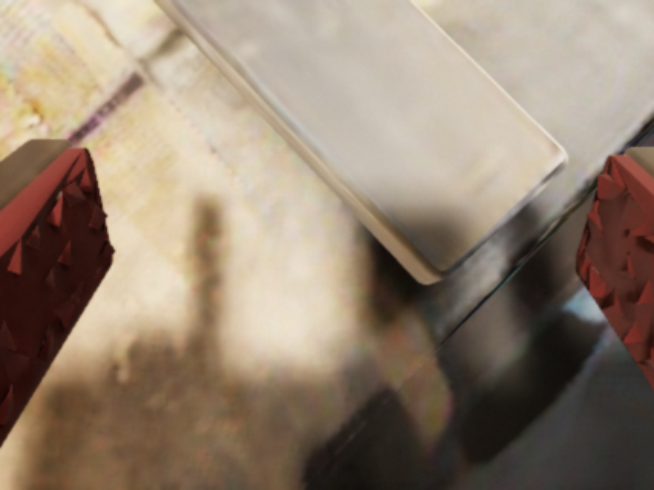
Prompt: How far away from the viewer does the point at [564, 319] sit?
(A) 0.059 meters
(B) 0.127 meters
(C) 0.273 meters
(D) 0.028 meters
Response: B

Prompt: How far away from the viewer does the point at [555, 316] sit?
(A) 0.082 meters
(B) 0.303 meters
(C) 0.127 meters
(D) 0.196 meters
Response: C

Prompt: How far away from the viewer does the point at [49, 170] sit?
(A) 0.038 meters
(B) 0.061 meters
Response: B

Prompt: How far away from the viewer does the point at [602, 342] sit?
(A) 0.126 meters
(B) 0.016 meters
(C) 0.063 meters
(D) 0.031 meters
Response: A

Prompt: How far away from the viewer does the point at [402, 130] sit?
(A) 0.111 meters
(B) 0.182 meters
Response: A

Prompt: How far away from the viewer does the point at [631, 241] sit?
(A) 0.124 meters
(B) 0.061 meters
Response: B

